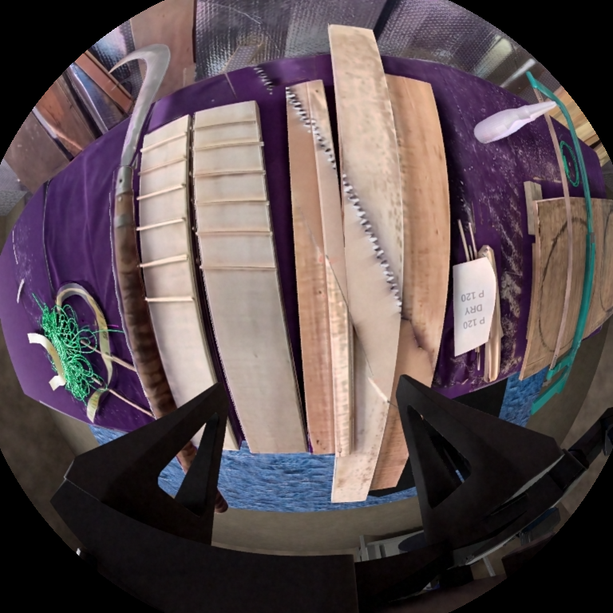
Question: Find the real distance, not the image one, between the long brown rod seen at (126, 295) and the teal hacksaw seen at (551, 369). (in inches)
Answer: Around 22.1 in.

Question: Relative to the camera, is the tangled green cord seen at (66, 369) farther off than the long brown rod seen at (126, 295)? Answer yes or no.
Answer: Yes.

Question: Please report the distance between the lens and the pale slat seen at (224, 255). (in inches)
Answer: Around 7.8 in.

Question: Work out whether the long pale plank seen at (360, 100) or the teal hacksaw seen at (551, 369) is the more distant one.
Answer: The teal hacksaw.

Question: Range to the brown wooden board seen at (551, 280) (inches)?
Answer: Around 6.6 in.

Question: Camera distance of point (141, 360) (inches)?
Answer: Around 7.9 in.

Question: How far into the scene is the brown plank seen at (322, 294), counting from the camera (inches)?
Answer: Around 8.2 in.

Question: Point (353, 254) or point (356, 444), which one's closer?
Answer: Point (353, 254).

